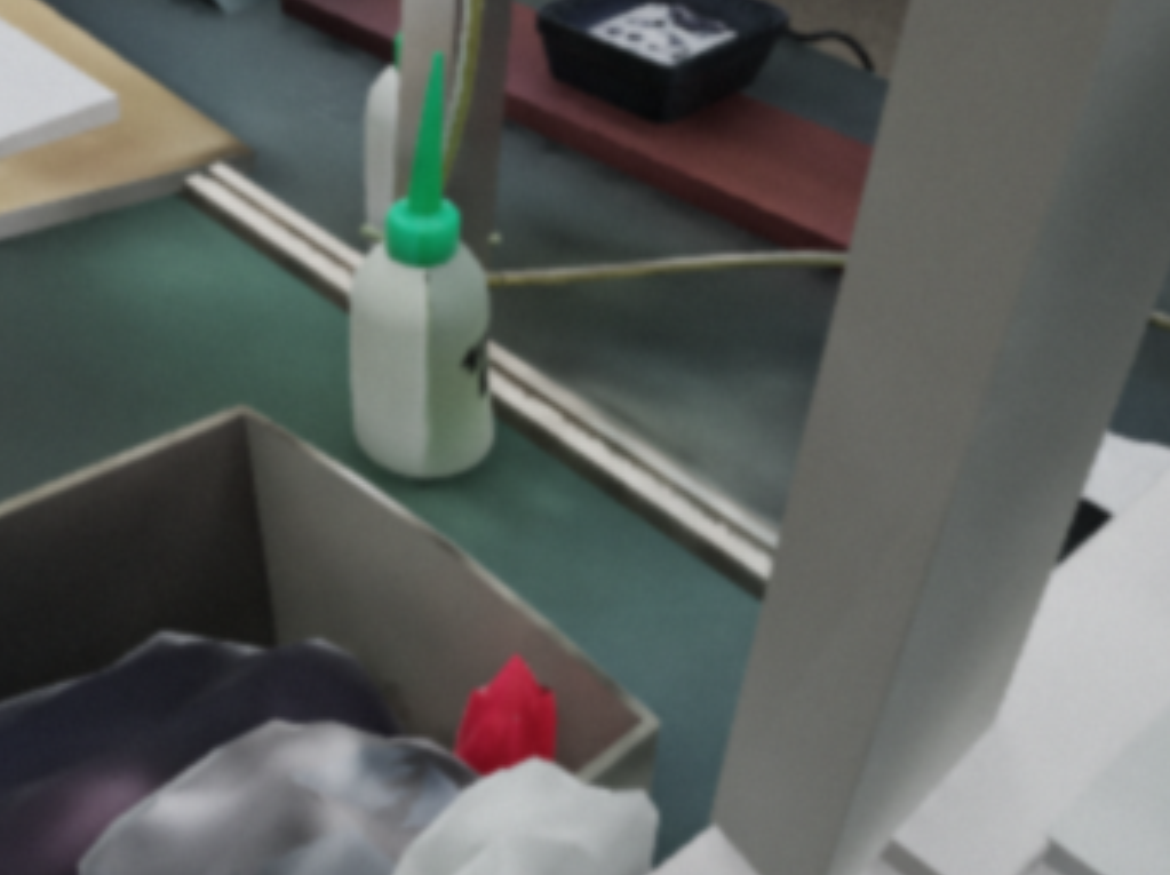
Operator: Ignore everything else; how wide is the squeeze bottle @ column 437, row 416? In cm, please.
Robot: 5.6 cm.
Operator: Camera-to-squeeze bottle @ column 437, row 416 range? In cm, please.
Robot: 65.5 cm.
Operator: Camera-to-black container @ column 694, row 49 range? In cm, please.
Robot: 92.5 cm.
